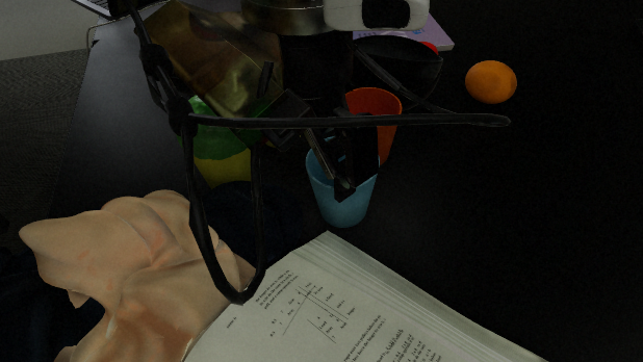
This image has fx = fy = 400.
**open gripper how much for the round orange fruit located at [485, 74]? Round it.**
0.08 m

**What's the range from the camera to the round orange fruit located at [485, 74]? Round it.**
0.59 m

